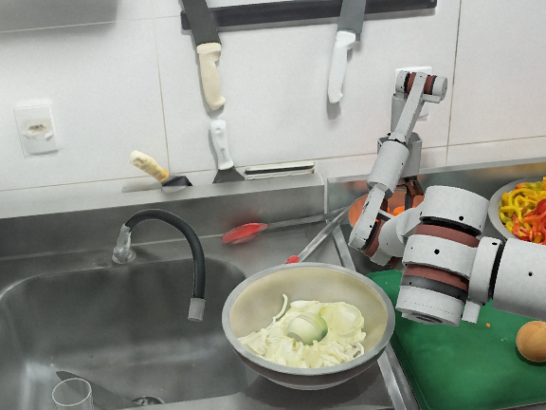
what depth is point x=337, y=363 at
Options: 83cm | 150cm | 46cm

150cm

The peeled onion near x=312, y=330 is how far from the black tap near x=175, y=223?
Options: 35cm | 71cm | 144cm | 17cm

35cm

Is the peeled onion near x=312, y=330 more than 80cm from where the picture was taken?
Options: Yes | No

Yes

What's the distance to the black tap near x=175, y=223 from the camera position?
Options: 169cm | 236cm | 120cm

169cm

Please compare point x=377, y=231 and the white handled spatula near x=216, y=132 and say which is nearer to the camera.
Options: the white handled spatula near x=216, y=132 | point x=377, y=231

point x=377, y=231

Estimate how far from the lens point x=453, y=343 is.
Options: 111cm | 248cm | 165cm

165cm

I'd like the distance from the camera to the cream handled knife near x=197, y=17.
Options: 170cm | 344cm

170cm

